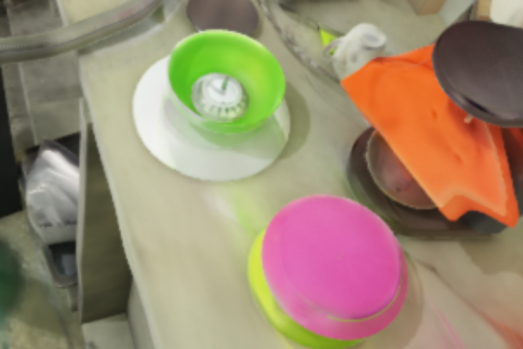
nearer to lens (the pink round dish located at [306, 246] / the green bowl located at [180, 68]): The pink round dish.
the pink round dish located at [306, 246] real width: 176 millimetres.
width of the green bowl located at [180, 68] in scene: 157 millimetres.
